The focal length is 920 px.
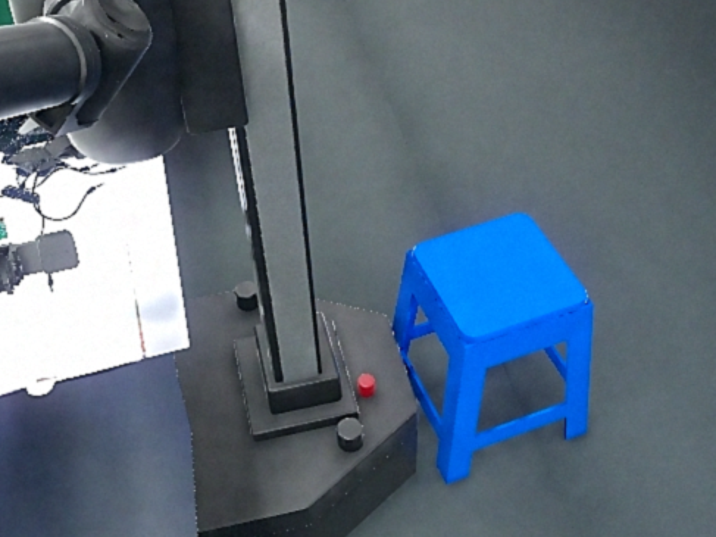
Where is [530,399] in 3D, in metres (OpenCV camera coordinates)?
(0.414, 0.315, 2.236)

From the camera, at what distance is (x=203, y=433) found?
1853 millimetres

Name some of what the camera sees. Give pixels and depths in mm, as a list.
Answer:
- stool [493,305]: 1846 mm

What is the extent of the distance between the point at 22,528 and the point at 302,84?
214.1 centimetres

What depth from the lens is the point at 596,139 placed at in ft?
9.445

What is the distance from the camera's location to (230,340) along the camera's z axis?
201.2 cm

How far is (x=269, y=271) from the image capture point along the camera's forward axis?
1561 mm

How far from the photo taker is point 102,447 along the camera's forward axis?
1.307m

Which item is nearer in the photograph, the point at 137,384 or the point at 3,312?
the point at 137,384

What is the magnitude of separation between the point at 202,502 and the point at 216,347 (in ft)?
1.215

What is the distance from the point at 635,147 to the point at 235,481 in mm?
1707

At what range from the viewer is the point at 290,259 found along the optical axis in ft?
5.093

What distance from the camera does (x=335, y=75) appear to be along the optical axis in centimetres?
314.4

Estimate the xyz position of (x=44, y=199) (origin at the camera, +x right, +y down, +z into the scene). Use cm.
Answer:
(-56.8, -12.5, 166.4)

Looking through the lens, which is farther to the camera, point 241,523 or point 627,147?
point 627,147

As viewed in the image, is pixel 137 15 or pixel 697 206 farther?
pixel 697 206

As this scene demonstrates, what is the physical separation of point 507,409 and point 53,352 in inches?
45.98

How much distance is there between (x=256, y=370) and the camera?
6.297ft
